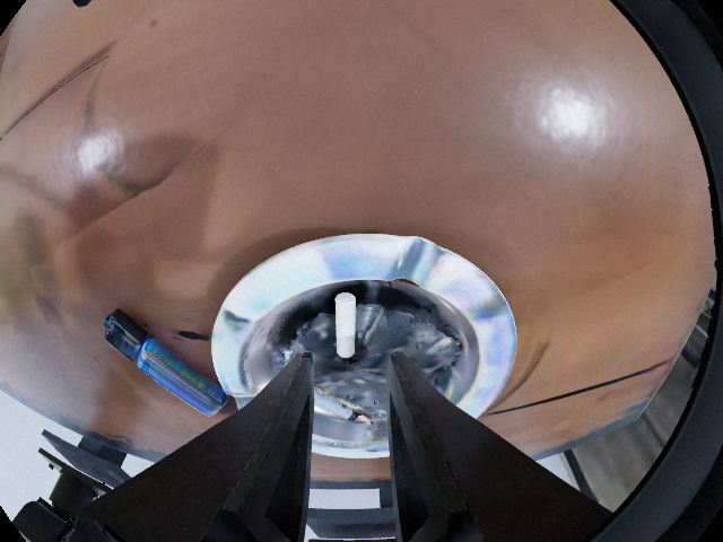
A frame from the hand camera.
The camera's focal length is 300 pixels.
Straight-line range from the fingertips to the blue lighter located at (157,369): 97 millimeters.
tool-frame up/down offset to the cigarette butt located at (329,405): 39 millimeters down.
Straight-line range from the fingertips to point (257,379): 43 millimeters.
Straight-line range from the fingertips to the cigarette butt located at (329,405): 42 millimeters.
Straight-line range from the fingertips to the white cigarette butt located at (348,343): 9 millimeters.
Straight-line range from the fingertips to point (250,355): 38 millimeters.
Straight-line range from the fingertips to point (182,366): 86 millimeters.
